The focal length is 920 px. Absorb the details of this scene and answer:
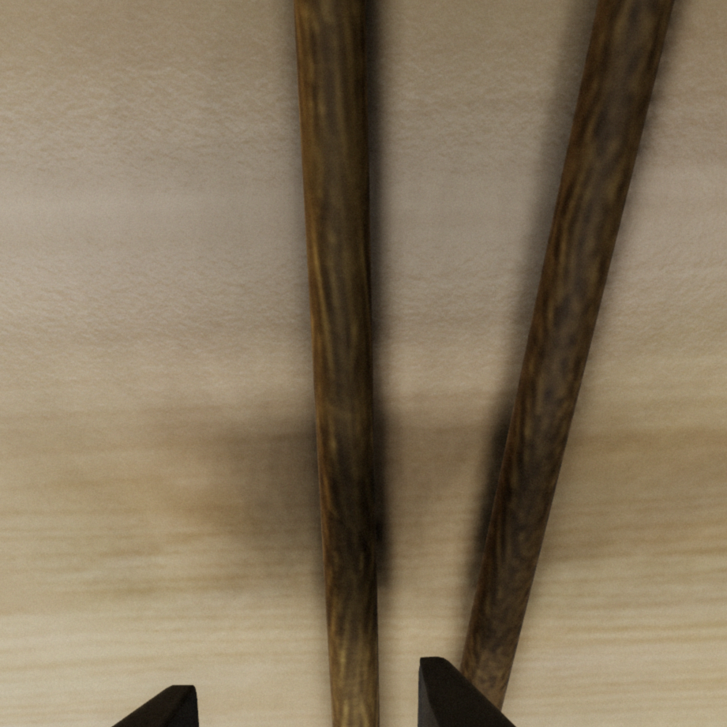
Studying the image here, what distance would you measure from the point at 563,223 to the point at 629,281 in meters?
0.013

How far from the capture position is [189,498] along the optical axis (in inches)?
4.15

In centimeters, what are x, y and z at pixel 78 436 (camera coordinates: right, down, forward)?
(-3.1, 0.8, 10.0)

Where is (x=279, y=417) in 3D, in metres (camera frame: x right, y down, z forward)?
(-0.009, 0.006, 0.098)

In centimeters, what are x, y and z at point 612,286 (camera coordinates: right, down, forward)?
(2.4, -0.7, 8.9)

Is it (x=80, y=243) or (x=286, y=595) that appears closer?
(x=80, y=243)

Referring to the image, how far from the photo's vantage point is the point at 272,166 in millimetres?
82

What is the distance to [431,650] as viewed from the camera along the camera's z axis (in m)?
0.122

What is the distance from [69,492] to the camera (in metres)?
0.105

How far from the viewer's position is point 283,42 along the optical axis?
7.5 centimetres

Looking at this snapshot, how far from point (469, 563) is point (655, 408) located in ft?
0.100

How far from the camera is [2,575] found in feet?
0.372

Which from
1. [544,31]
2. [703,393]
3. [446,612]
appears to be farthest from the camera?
[446,612]

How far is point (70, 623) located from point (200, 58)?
77mm

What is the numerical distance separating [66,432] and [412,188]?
47 mm

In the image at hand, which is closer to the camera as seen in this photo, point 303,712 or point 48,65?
point 48,65

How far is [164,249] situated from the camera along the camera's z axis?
87 millimetres

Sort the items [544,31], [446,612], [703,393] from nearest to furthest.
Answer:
[544,31] → [703,393] → [446,612]

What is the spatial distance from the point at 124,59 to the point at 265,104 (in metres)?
0.012

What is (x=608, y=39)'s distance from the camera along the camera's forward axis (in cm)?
7.0

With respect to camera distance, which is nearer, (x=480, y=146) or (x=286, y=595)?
(x=480, y=146)

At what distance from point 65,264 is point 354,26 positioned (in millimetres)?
37

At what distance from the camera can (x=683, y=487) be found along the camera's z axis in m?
0.104
